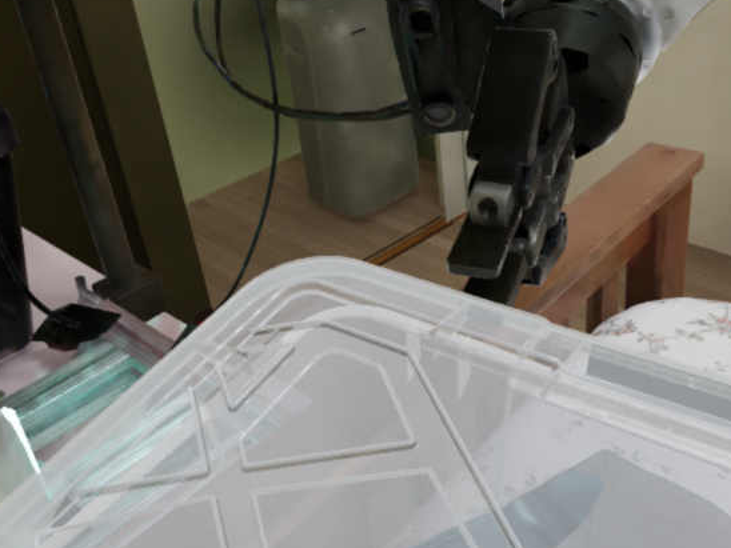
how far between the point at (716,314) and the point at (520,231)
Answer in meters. 0.487 m
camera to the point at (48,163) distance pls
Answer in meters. 1.767 m
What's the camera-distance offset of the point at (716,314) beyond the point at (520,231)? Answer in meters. 0.403 m
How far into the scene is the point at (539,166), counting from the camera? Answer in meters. 0.374 m
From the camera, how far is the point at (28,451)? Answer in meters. 0.571 m
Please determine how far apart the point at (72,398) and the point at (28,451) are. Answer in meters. 0.166 m
